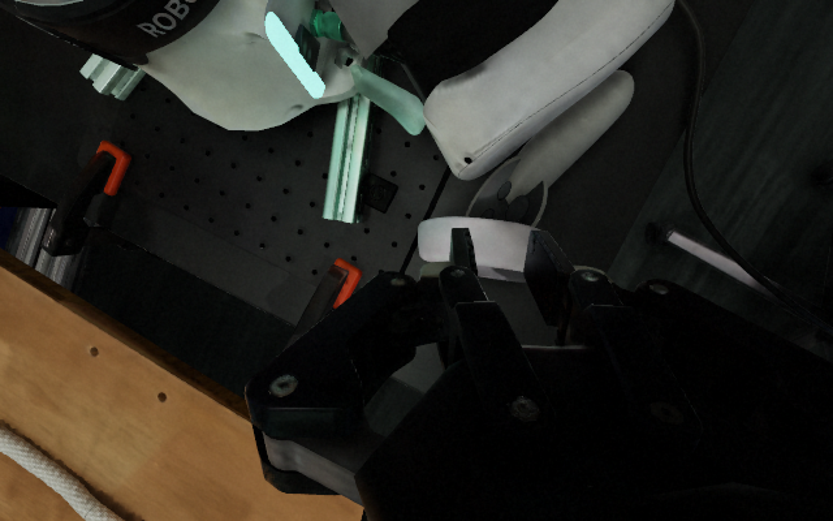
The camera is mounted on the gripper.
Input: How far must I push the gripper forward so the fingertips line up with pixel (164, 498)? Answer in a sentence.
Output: I'd say 8.9 cm.
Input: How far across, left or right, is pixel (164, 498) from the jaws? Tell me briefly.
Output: Estimate: 27.7 cm left.
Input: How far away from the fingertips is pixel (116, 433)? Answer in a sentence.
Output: I estimate 42.9 cm.
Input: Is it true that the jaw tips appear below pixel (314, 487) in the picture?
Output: No.
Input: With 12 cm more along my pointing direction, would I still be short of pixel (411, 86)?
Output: yes
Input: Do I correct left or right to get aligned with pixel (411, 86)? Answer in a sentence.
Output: Pretty sure it's left.
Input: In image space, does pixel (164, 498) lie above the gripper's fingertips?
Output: No.
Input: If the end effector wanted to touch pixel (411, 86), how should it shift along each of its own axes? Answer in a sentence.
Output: Move 3.9 cm left, 4.9 cm up and 19.2 cm forward.
